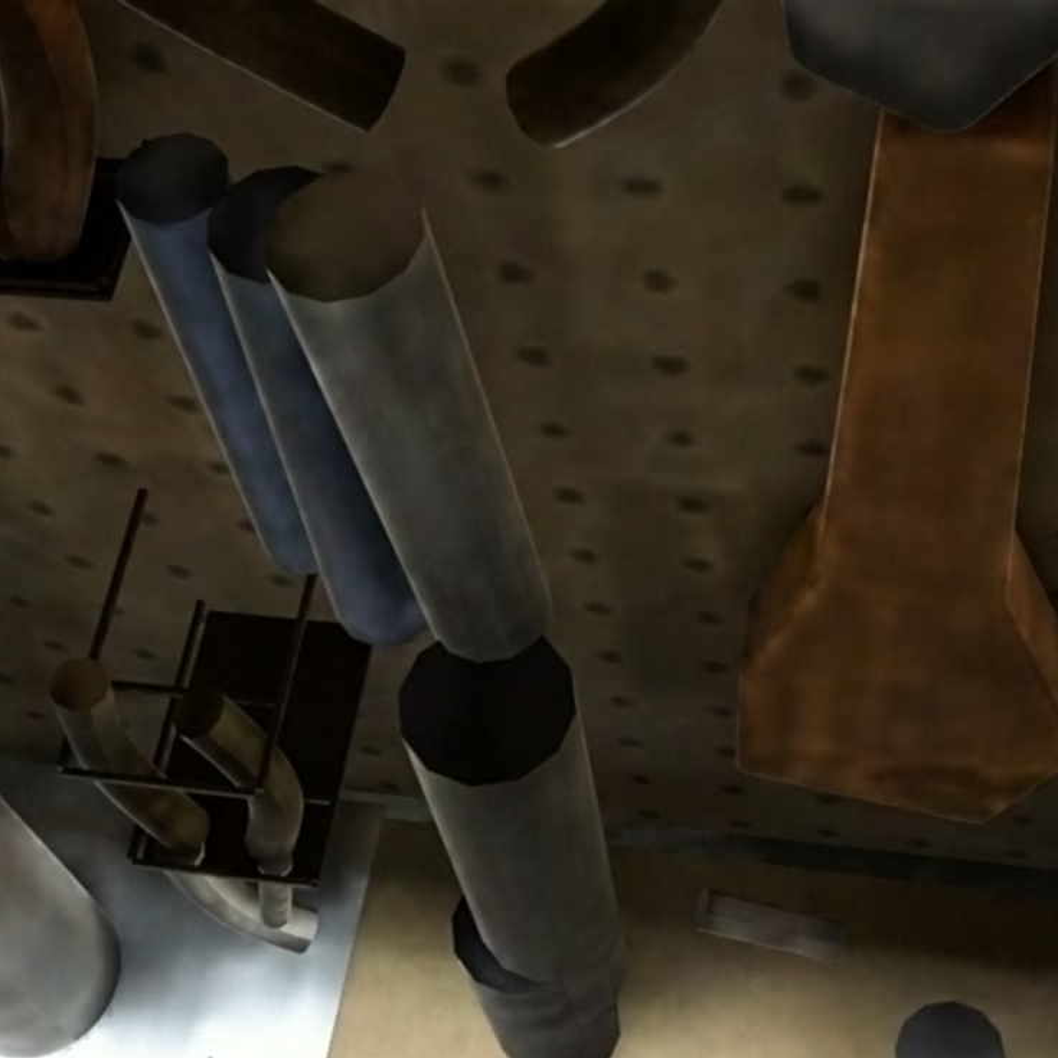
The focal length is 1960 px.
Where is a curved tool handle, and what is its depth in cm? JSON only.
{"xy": [111, 753], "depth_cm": 41.1}
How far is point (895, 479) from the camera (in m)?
0.334
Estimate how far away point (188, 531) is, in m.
0.453
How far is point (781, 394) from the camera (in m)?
0.364
